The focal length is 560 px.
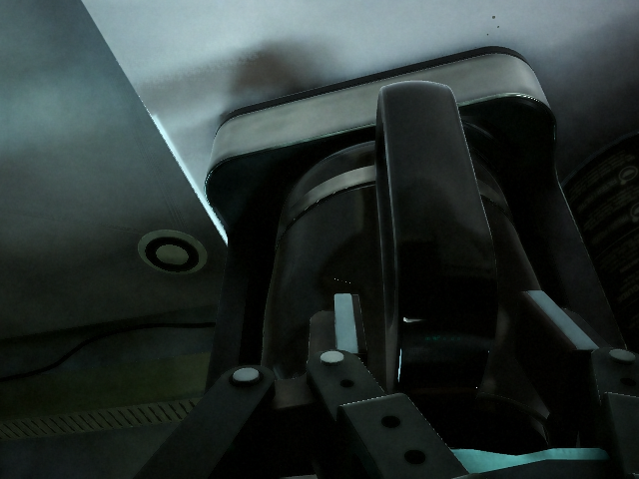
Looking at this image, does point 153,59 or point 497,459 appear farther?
point 153,59

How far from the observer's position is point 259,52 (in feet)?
1.04

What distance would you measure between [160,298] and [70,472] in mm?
226

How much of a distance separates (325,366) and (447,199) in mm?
86

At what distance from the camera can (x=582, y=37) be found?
12.20 inches

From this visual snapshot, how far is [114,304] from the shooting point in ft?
2.39

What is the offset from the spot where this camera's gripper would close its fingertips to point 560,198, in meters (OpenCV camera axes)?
(0.096, -0.046, 0.133)

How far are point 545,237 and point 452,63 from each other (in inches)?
4.24

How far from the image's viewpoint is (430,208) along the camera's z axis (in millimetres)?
181

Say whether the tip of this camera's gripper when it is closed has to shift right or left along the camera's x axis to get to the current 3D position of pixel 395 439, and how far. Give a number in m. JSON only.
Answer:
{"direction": "left", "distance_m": 0.023}

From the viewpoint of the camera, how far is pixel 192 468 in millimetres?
91

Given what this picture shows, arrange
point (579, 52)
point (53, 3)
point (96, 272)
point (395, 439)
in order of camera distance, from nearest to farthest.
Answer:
point (395, 439) < point (579, 52) < point (53, 3) < point (96, 272)

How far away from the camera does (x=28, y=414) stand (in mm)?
647

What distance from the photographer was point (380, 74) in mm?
322

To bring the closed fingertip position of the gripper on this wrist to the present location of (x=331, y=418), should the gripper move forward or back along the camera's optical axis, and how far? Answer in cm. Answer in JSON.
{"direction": "back", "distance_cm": 6.4}

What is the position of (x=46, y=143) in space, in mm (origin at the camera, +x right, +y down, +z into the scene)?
(-261, -92, 533)

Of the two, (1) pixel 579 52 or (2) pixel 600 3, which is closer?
(2) pixel 600 3

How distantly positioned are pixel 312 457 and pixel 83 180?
1.708ft

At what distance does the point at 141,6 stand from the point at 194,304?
0.48m

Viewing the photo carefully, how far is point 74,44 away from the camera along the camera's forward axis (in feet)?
1.50

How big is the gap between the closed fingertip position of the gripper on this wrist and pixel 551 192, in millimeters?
174

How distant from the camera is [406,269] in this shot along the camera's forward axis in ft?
0.56

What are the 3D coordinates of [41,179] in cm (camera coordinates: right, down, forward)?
(-28.3, -6.2, 56.7)

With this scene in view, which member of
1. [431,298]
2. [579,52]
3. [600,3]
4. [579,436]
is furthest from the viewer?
[579,52]

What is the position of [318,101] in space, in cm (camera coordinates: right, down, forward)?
(-0.1, -8.0, 32.2)

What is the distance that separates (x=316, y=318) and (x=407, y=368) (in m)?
0.06
